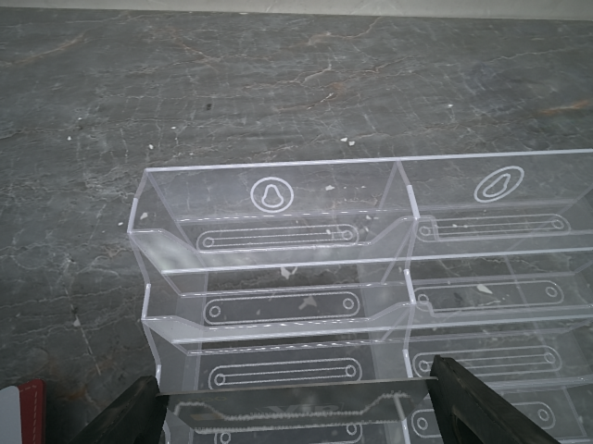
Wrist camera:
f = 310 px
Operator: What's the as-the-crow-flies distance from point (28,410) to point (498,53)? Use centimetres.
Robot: 47.7 cm
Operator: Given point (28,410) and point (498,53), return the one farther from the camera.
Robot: point (498,53)
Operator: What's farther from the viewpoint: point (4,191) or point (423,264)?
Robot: point (4,191)
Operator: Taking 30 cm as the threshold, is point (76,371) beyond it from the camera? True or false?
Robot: false
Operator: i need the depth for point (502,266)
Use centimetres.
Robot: 20.2 cm
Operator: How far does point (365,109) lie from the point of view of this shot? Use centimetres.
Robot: 28.2 cm
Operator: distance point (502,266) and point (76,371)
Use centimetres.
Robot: 26.6 cm
